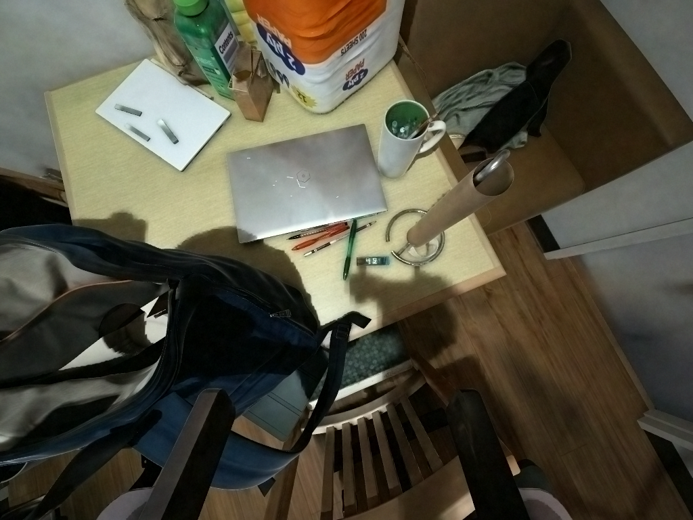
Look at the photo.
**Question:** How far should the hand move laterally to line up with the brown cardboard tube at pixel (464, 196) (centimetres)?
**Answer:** Right 14.2 centimetres

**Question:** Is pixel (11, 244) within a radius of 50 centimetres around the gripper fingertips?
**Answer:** Yes

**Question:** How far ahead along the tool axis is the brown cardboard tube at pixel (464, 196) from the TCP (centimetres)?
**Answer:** About 21.2 centimetres

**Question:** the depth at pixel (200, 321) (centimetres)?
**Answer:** About 28.1 centimetres

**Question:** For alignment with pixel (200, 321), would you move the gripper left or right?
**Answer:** Left

